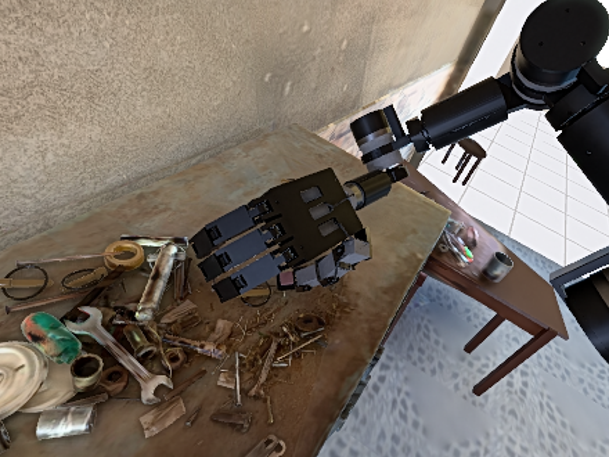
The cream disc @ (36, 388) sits 0.41 metres from the camera.
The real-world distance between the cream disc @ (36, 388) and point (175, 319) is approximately 0.16 metres.
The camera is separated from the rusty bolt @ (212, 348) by 0.48 metres.
